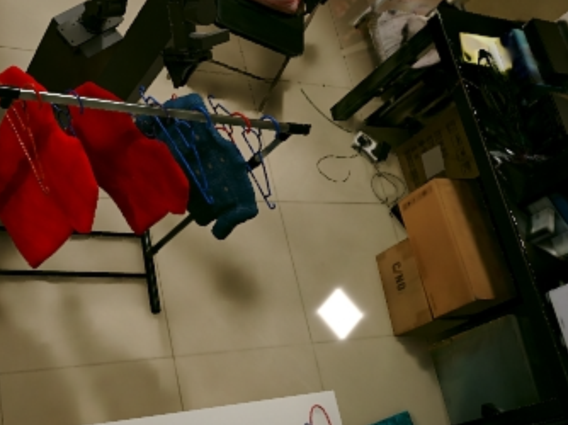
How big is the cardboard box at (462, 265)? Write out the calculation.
Real size ≈ 54.7 cm
Edges: (433, 178), (478, 312)
Size in the image = √((478 - 433)² + (312 - 178)²) = 141 px
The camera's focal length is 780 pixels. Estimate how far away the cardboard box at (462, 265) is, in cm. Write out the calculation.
Depth = focal length · real size / size in the image = 780 · 54.7 / 141 = 302.6 cm
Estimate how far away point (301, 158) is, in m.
3.319
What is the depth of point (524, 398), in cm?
282.9
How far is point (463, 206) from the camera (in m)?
2.992
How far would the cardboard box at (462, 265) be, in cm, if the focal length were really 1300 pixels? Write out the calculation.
Depth = focal length · real size / size in the image = 1300 · 54.7 / 141 = 504.3 cm
